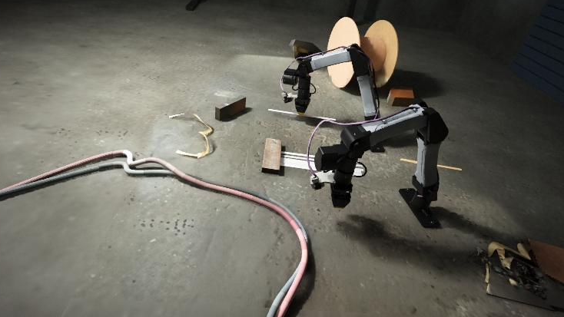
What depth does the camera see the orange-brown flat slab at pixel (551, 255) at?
111.9 cm
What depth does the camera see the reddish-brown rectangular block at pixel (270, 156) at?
133.9 cm
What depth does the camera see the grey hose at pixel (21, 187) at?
103.3 cm
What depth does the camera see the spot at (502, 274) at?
103.1 cm
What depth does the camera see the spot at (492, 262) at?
106.4 cm
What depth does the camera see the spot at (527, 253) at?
111.4 cm
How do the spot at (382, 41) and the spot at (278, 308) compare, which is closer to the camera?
the spot at (278, 308)
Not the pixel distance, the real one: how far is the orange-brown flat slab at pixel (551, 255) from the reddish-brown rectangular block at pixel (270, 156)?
105.3 cm
